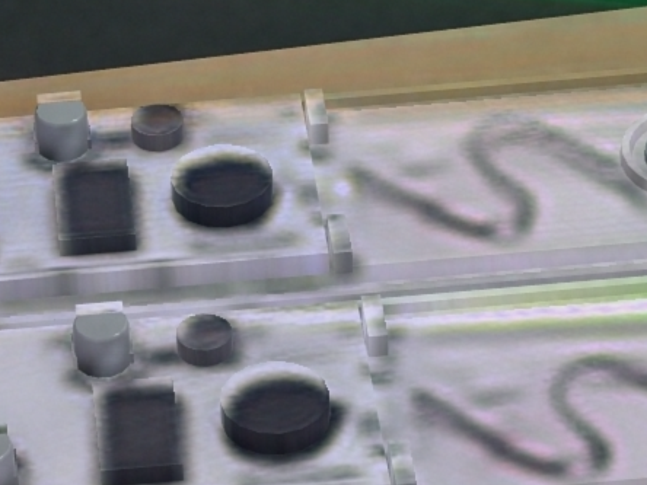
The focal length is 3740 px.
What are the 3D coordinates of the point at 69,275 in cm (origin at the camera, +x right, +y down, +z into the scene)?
(-2.7, 0.4, 39.3)

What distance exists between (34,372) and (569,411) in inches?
2.14

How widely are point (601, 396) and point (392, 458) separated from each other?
24mm

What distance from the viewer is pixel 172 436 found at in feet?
1.213

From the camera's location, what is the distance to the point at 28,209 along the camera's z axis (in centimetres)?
40.2

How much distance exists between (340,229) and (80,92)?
45mm

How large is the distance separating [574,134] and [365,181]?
24 millimetres

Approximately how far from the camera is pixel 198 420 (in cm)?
37.5

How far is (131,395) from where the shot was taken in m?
0.375

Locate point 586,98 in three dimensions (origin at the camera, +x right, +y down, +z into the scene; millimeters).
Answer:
(29, -16, 420)

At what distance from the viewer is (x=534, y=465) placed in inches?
14.67

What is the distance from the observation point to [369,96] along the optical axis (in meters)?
0.421

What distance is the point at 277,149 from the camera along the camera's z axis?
0.409m

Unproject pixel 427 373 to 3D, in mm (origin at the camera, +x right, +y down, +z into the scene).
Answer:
(11, 13, 384)

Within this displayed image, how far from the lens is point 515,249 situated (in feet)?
1.309

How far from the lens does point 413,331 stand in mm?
389
